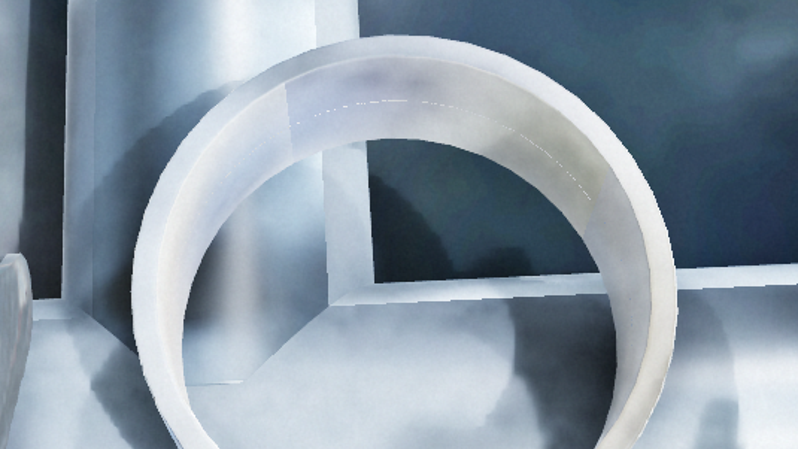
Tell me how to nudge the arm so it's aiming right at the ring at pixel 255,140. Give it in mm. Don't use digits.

left fourteen millimetres and up eight millimetres

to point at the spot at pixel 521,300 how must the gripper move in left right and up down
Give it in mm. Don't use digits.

right eleven millimetres and down ten millimetres

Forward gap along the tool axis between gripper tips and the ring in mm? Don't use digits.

nine millimetres

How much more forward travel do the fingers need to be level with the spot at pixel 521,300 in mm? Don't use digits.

fourteen millimetres

